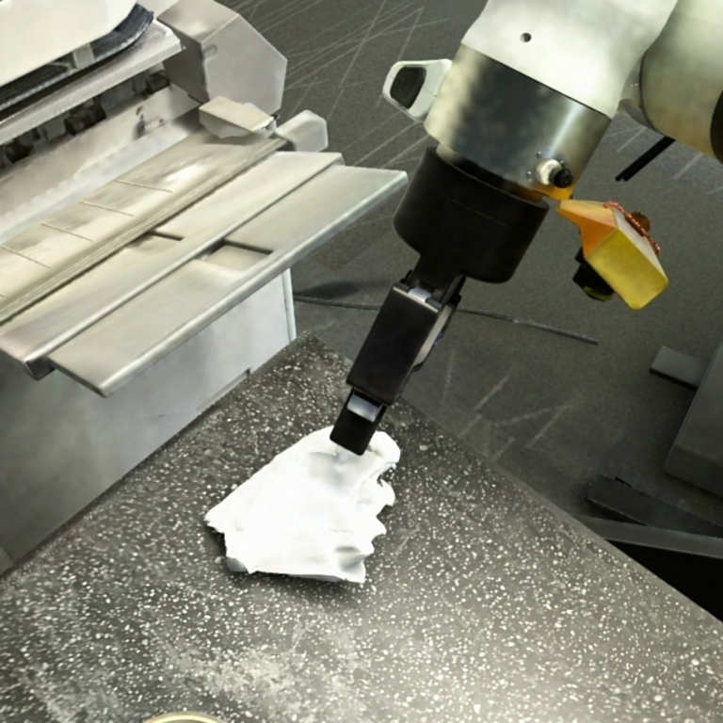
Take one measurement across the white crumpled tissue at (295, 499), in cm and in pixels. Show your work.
Physical size ≈ 9.6 cm
Endpoints: (231, 493), (382, 508)
Size in pixels = sqrt((382 - 231)^2 + (508 - 493)^2) = 152 px
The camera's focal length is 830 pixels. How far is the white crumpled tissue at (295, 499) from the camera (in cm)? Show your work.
Distance = focal length * physical size / size in pixels = 830 * 9.6 / 152 = 52.4 cm
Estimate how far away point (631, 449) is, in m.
1.58
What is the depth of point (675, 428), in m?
1.61
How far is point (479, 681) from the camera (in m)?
0.47
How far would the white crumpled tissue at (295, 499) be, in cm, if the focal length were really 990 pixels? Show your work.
Distance = focal length * physical size / size in pixels = 990 * 9.6 / 152 = 62.5 cm
